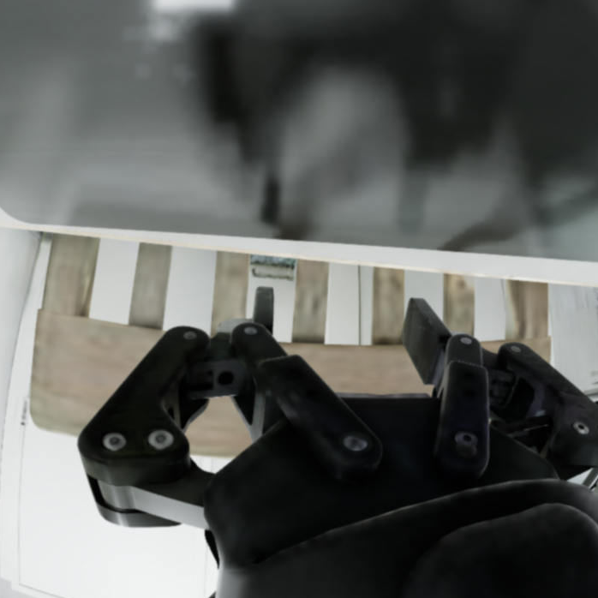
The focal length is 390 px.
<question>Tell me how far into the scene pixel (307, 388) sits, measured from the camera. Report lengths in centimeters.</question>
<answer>9.2cm</answer>
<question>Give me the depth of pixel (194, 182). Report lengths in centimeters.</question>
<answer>11.2cm</answer>
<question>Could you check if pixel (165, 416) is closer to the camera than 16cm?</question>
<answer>yes</answer>
